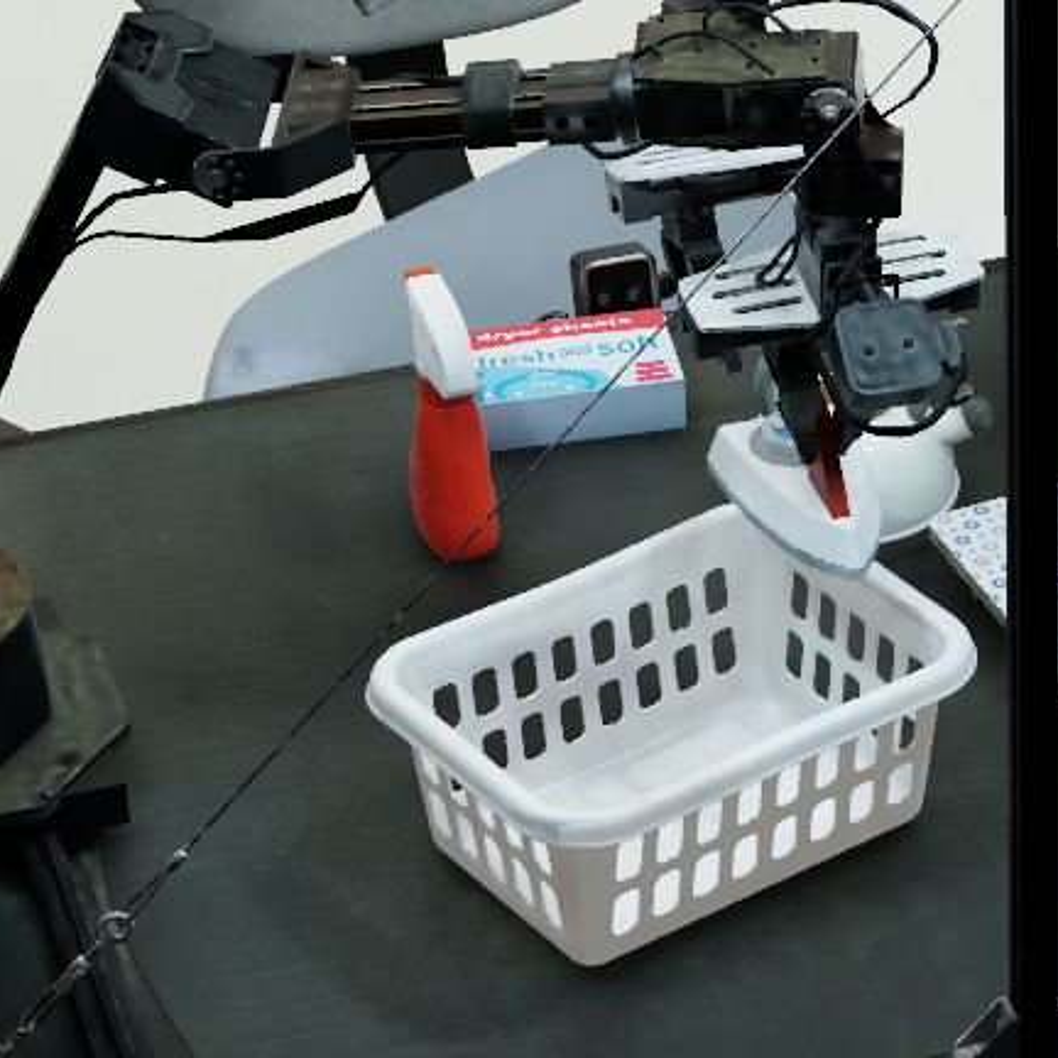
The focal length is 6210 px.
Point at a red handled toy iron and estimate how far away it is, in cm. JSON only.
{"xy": [841, 513], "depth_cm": 316.5}
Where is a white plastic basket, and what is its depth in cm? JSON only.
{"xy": [706, 814], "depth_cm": 325.6}
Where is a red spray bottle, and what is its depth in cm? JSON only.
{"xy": [449, 466], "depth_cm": 344.4}
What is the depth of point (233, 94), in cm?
306.8
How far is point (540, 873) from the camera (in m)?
3.134
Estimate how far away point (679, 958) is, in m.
3.164
